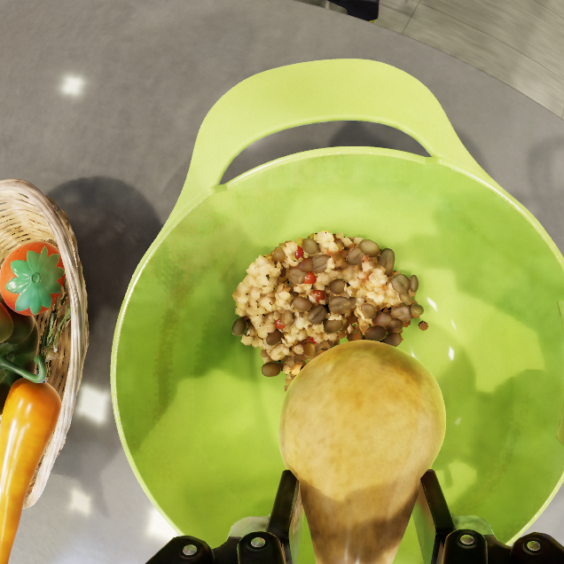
Depth estimate for the yellow pear near (353,394), please.
Options: 12.2cm | 20.7cm
12.2cm
What is the depth value of the food scraps near (316,310)?
Options: 31.3cm | 18.8cm
18.8cm
What's the as-the-crow-flies distance from the orange carrot near (25,425) to the food scraps near (316,310)?
Options: 18.6cm | 13.0cm | 37.7cm | 26.5cm
18.6cm
Which is nearer to us in this shot, the orange carrot near (25,425) or the surface at (415,434)?
Options: the surface at (415,434) | the orange carrot near (25,425)
the surface at (415,434)
